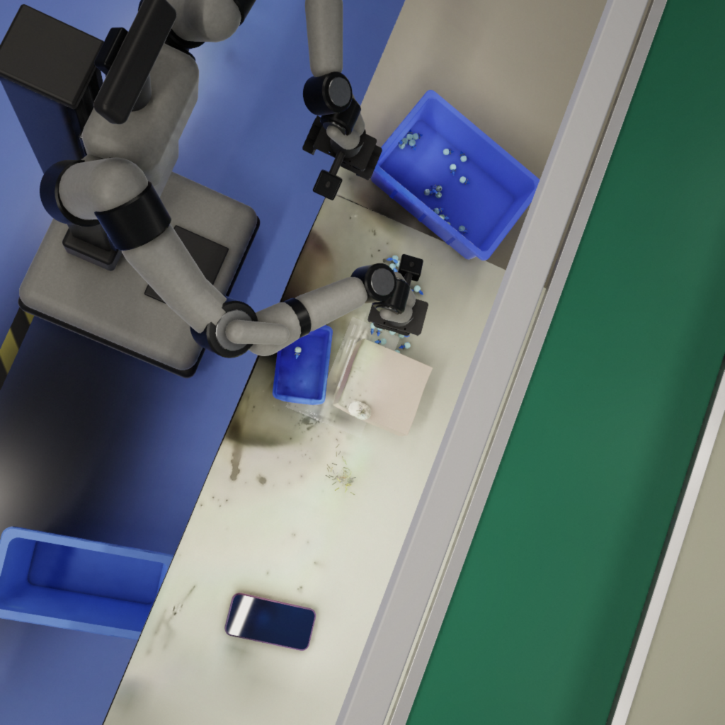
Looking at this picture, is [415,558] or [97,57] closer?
[415,558]

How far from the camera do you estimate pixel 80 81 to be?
128.0 cm

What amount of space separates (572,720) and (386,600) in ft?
3.23

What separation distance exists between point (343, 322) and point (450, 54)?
629mm

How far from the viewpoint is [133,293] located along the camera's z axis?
7.465 ft

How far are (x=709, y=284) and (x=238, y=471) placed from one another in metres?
1.10

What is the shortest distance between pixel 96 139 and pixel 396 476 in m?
0.86

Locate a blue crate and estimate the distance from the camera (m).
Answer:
(417, 170), 1.860 m

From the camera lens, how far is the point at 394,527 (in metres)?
1.77

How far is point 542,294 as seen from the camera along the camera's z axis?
6.194 ft

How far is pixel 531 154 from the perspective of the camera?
6.298 ft

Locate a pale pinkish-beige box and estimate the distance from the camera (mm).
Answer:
(391, 406), 1737 mm

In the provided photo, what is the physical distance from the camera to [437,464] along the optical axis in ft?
3.42

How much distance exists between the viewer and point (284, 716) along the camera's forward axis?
168.7cm

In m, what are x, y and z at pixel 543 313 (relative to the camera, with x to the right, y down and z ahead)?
(0.377, -0.103, 1.870)

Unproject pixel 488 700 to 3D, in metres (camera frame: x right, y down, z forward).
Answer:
(0.248, 0.668, 1.770)

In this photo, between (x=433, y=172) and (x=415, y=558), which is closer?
(x=415, y=558)

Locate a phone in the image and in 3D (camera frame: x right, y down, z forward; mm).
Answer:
(285, 625), at (-145, 497, 1693)

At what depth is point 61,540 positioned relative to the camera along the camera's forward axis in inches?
80.32

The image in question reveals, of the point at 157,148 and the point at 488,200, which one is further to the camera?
the point at 488,200
